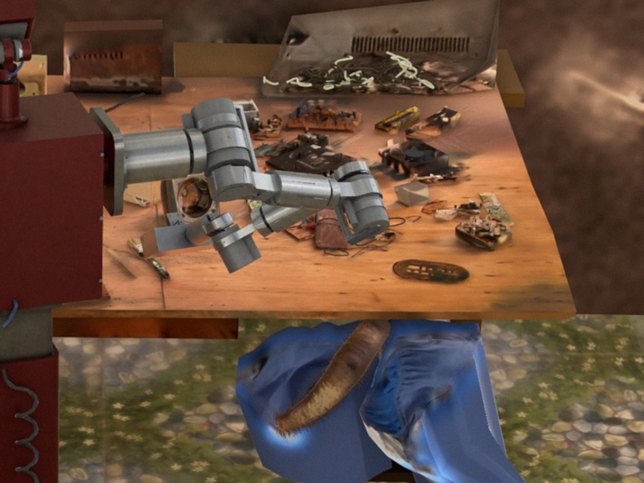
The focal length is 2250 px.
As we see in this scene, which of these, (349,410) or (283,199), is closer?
(283,199)

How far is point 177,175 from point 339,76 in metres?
1.488

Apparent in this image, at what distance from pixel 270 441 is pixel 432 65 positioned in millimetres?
1376

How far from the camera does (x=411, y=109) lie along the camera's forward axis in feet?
16.268

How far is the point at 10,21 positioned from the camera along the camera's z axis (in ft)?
11.319

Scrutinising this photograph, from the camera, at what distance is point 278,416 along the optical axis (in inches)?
162.58

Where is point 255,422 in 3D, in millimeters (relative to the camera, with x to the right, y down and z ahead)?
(-124, 338, 4197)

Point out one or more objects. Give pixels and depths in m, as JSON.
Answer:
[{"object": "brown box", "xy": [98, 56], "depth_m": 4.985}]

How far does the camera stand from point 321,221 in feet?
14.627

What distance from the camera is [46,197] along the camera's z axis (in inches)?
137.36

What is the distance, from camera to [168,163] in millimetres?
3600

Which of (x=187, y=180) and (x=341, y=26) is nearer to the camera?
(x=187, y=180)

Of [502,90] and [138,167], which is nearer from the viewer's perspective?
[138,167]

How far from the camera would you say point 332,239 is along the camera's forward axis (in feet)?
14.411

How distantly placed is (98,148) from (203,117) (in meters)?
0.236

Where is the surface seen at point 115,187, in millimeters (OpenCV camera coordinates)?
(-326, -85, 3547)

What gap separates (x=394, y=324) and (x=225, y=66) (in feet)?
3.956

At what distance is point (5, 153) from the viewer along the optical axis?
3431 mm
